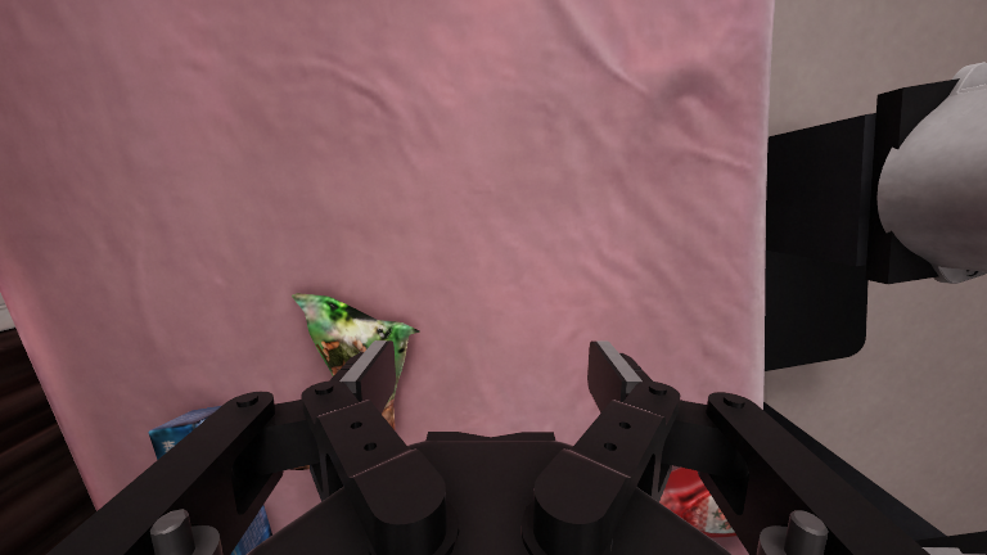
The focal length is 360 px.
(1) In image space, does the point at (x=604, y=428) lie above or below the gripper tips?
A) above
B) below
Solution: B
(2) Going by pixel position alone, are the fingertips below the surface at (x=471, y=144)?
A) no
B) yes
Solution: B
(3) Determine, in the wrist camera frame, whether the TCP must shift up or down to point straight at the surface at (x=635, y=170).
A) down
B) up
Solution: B
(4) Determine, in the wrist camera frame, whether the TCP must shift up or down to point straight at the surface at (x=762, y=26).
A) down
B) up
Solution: B
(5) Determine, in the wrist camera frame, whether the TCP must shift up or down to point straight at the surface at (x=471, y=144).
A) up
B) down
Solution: A
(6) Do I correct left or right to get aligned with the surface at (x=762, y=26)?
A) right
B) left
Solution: A
